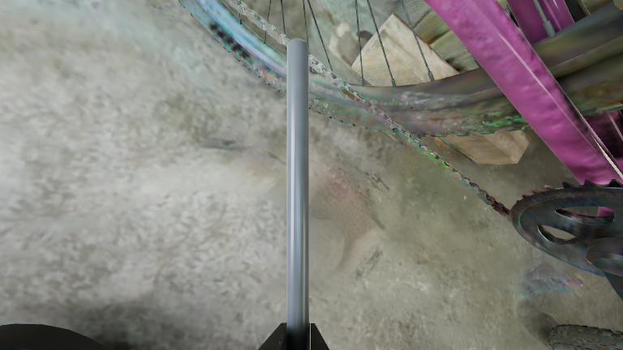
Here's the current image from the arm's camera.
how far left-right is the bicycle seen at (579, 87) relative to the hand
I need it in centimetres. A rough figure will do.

18 centimetres right

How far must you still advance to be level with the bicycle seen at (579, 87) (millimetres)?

77 millimetres

